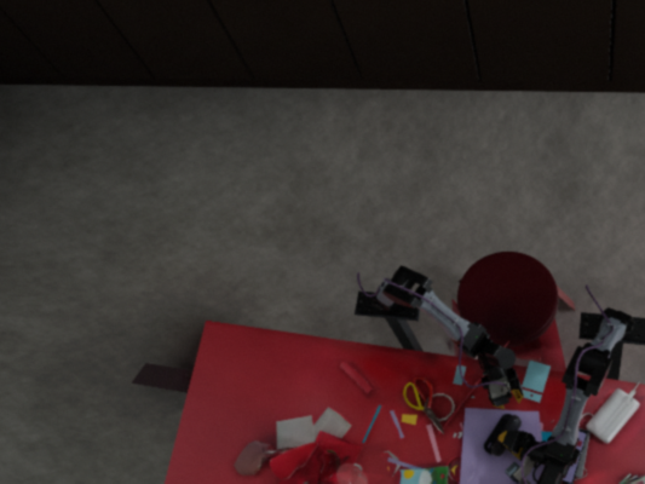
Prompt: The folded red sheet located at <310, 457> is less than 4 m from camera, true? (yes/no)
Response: Yes.

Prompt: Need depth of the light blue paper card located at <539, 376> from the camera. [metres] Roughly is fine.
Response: 2.6 m.

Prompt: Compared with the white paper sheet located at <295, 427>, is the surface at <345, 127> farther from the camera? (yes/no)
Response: Yes.

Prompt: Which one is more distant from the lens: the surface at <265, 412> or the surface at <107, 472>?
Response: The surface at <107, 472>.

